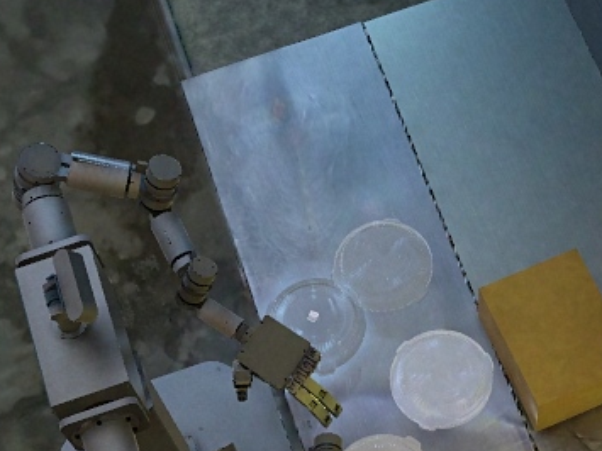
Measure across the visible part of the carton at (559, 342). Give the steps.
Real size ≈ 36.2 cm
Opposite edges: (523, 269), (592, 408)
Size in the image = sqrt((592 - 523)^2 + (408 - 269)^2) = 155 px
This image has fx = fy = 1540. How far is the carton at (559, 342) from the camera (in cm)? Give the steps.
Depth = focal length * real size / size in the image = 1540 * 36.2 / 155 = 359.7 cm
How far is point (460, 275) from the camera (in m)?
3.783
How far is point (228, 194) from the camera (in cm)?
392.5
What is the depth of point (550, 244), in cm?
380.3
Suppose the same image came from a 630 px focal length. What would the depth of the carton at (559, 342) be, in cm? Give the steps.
Depth = focal length * real size / size in the image = 630 * 36.2 / 155 = 147.1 cm
